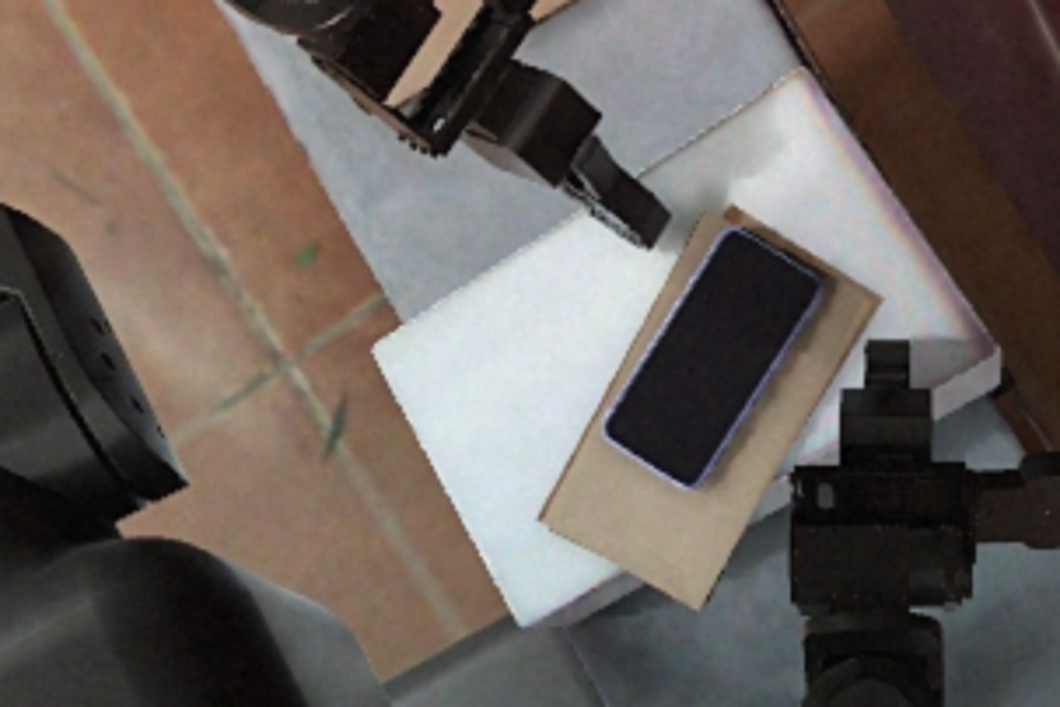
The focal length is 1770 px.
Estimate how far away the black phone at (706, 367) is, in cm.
114.5
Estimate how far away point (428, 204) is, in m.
1.34
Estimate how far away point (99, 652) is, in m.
0.55
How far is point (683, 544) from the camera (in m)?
1.16
